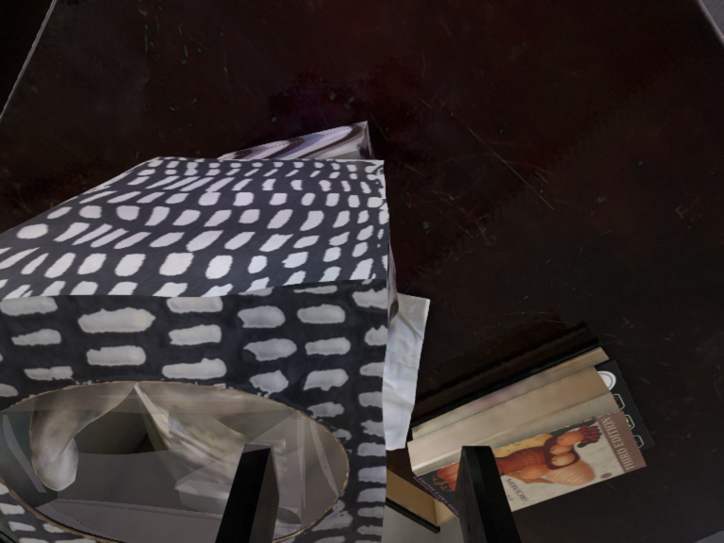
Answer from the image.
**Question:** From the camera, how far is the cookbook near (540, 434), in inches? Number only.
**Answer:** 15.3

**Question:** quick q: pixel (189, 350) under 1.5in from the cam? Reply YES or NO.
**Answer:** NO.

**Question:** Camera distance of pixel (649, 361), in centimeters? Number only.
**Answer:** 42.1

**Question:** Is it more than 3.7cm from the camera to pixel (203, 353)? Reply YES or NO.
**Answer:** YES.

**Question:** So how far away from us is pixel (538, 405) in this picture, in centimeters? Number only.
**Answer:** 39.0

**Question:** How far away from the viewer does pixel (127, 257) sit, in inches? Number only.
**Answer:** 3.9

